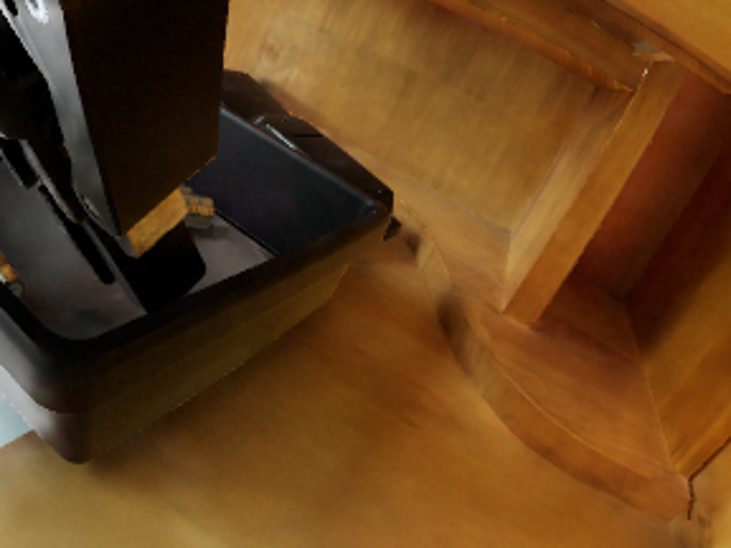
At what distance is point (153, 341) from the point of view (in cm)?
10.9

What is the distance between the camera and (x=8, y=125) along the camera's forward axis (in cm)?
8.6

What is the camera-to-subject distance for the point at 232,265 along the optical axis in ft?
0.76

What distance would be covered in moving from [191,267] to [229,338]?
28 millimetres

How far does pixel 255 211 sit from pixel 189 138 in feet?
0.54

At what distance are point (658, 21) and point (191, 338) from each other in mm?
138

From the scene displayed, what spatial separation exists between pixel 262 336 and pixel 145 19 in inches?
5.45

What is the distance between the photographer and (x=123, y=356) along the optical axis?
101 mm

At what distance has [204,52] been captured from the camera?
7.7 cm

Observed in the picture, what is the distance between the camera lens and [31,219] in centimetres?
19.0

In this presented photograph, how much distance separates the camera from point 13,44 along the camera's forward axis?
0.261 feet

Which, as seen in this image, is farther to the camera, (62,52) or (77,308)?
(77,308)

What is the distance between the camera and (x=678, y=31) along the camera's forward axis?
116 millimetres

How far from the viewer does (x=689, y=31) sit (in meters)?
0.12

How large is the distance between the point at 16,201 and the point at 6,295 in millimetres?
124

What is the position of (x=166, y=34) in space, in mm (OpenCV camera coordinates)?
(-27, -32, 66)

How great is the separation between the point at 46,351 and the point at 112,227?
0.03 metres

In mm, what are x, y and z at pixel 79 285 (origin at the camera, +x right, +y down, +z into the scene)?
(-99, 4, 175)

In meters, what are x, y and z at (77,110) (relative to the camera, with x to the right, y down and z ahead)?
(-0.038, -0.021, 0.064)
